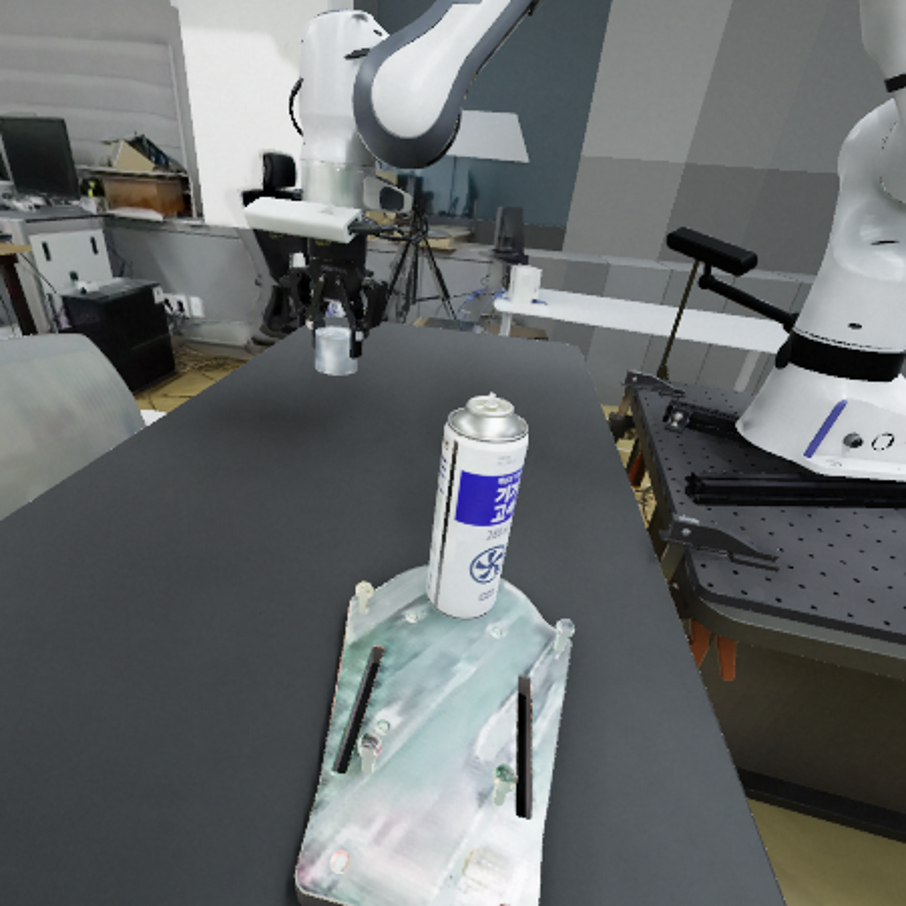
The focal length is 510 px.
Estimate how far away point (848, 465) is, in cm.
61.0
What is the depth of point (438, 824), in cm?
28.8
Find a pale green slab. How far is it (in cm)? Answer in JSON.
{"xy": [450, 828], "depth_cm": 28.7}
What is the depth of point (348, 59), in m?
0.51
